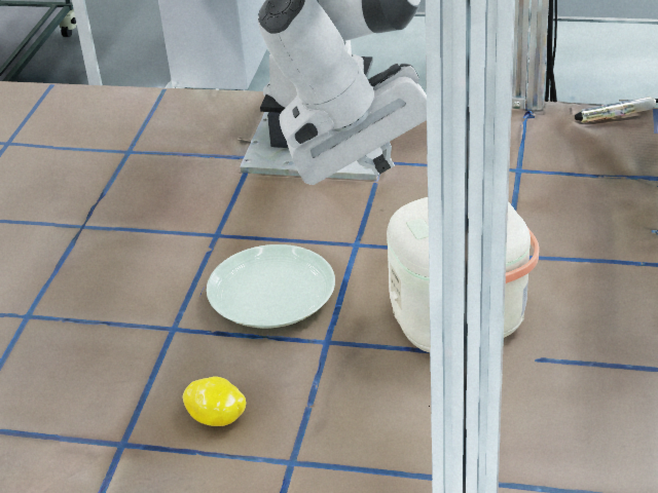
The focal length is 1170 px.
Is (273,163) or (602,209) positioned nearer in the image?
(602,209)

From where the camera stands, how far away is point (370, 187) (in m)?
2.04

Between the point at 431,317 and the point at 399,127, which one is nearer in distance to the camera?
the point at 431,317

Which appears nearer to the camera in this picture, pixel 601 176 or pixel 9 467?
pixel 9 467

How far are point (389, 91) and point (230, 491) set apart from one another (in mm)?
557

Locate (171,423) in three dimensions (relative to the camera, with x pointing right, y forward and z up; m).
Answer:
(-0.218, 1.611, -0.244)

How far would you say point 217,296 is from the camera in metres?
1.81

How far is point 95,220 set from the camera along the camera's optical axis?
2.01 m

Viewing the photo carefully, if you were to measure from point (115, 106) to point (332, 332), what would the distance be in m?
0.83

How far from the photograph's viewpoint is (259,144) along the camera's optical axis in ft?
7.05

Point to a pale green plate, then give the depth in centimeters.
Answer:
(238,294), 181.5 centimeters

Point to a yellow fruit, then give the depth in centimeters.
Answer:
(208, 393), 157.9 centimeters

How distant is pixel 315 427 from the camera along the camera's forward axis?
1.59m

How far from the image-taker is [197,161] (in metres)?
2.14

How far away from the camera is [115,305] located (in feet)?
5.99

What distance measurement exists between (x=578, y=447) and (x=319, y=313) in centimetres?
45.1

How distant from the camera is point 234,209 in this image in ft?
6.61

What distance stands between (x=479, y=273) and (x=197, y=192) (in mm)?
1153

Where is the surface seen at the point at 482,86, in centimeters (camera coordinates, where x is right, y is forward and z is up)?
(11.4, 86.4, 11.8)
